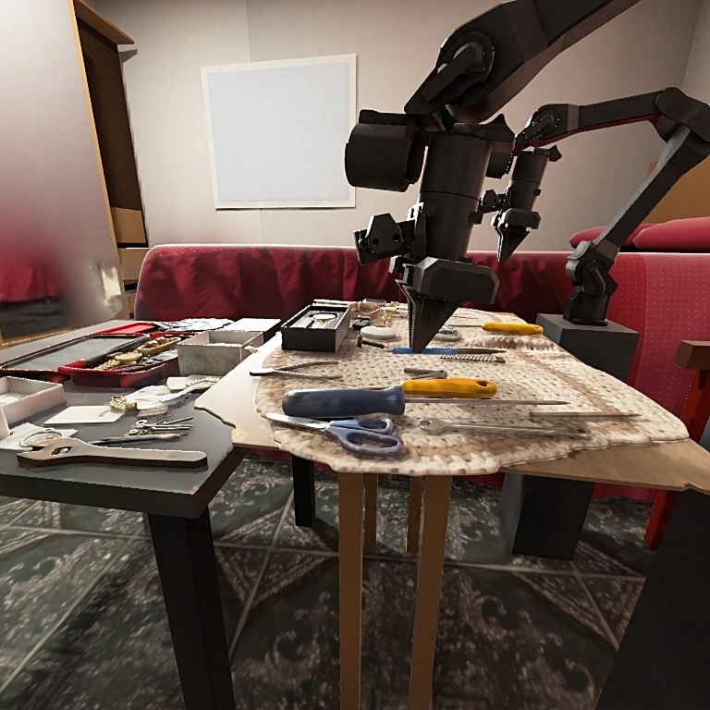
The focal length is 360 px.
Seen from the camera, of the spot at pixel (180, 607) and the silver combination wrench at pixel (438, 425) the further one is the spot at pixel (180, 607).
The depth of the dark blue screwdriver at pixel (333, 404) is 12 in.
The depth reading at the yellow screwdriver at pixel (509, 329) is 25 in.
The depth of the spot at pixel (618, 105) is 25 in.
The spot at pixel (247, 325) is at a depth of 26 in.
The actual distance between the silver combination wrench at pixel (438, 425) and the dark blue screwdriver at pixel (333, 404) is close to 4 in.
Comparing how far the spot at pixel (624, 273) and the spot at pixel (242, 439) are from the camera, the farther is the spot at pixel (624, 273).
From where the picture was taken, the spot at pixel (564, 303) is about 35 in away.
